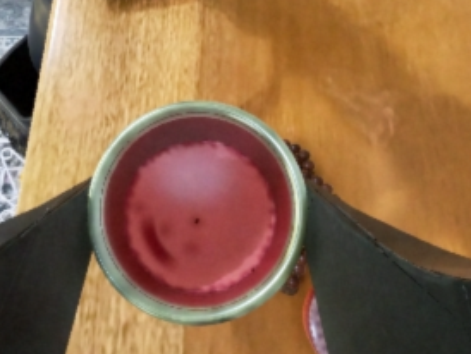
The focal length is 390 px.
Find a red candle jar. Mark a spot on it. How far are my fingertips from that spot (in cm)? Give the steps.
Where the fingertips would meet: at (198, 175), depth ≈ 14.4 cm
Red candle jar: at (234, 236), depth ≈ 18.6 cm
Forward = object depth − fingertip depth = 18.6 − 14.4 = 4.2 cm
Right of the fingertips ≈ 1.7 cm
Down from the fingertips ≈ 3.5 cm
Total distance = √(forward² + right² + down²) = √(4.2² + 1.7² + 3.5²) = 5.7 cm
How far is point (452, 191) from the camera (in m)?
0.309
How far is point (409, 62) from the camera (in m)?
0.344
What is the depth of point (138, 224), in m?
0.176
